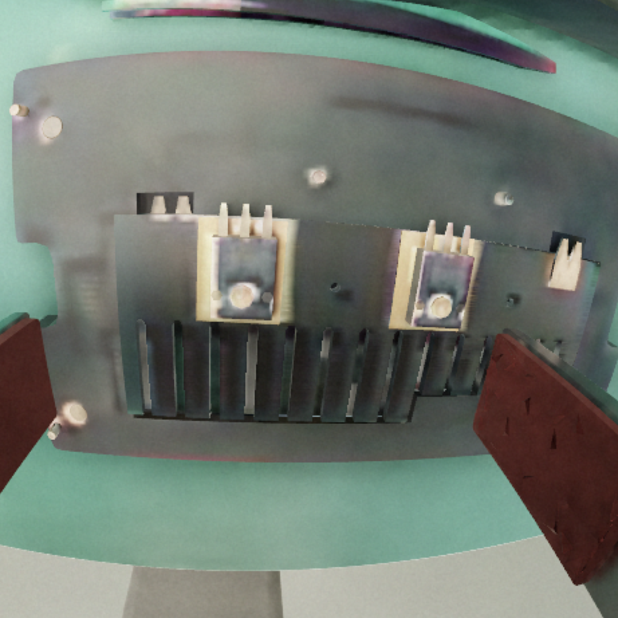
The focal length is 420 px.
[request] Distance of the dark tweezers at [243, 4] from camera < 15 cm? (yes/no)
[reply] Yes
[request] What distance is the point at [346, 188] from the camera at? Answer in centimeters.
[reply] About 10.5 cm
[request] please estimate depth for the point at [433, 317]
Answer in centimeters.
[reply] About 11.4 cm
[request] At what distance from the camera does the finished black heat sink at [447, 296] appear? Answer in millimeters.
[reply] About 112 mm
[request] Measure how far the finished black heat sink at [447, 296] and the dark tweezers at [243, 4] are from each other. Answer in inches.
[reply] About 3.8 in
